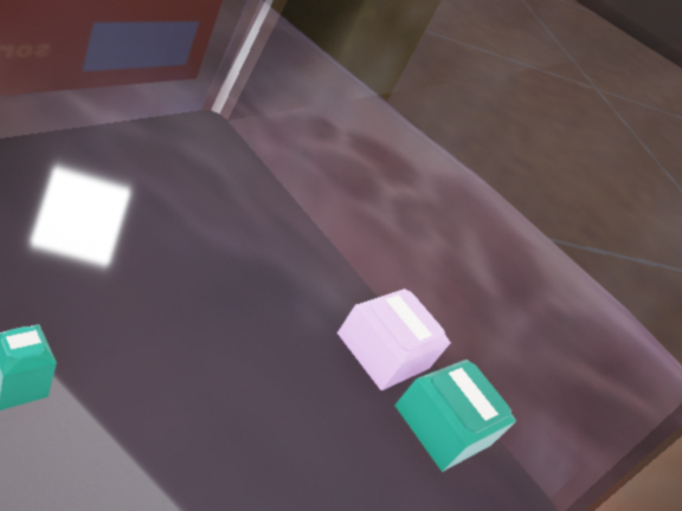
Query: what is distance of the green brick seen at (x=25, y=370) to the camera
Result: 0.100 m
Query: What's the distance from my viewpoint to pixel (x=413, y=311)?
Result: 0.144 m
Query: What's the range from the camera to pixel (x=4, y=345)?
Result: 0.099 m
Query: From the camera's point of view, how much farther is pixel (x=445, y=376) than pixel (x=40, y=343)?
Result: 0.033 m
Query: Pick the farther one: pixel (x=33, y=394) or pixel (x=461, y=381).
Result: pixel (x=461, y=381)
